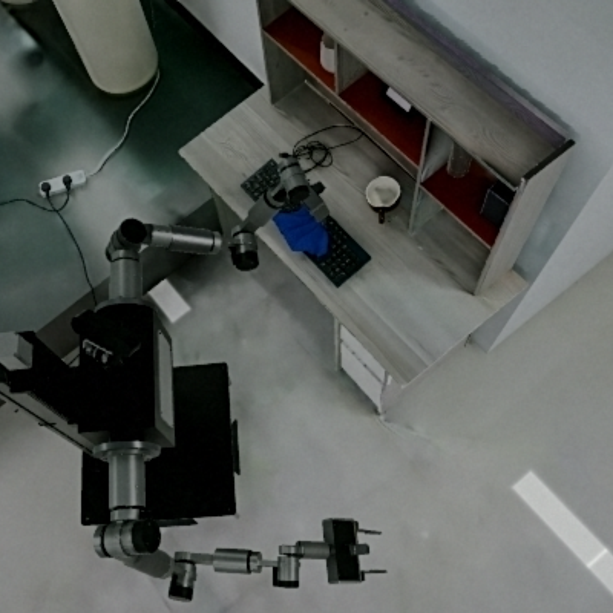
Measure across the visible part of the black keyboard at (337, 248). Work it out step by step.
Real span ≈ 13.1 cm
Edges: (318, 268), (350, 236)
Span in the image = √((350 − 318)² + (268 − 236)²) = 45 px
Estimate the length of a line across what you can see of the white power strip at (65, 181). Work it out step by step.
Real span ≈ 18.2 cm
Edges: (39, 190), (85, 176)
Span in the image = √((85 − 39)² + (190 − 176)²) = 48 px
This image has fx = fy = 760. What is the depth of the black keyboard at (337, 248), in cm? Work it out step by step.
Depth = focal length × real span ÷ span in the image = 760 × 13.1 ÷ 45 = 221.2 cm
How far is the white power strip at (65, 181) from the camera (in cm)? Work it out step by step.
Depth = focal length × real span ÷ span in the image = 760 × 18.2 ÷ 48 = 288.2 cm
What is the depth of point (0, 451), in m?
2.908
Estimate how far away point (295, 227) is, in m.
2.223
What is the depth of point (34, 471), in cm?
285.9
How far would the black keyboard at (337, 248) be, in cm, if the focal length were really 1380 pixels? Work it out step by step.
Depth = focal length × real span ÷ span in the image = 1380 × 13.1 ÷ 45 = 401.7 cm
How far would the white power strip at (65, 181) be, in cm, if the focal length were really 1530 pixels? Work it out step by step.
Depth = focal length × real span ÷ span in the image = 1530 × 18.2 ÷ 48 = 580.1 cm
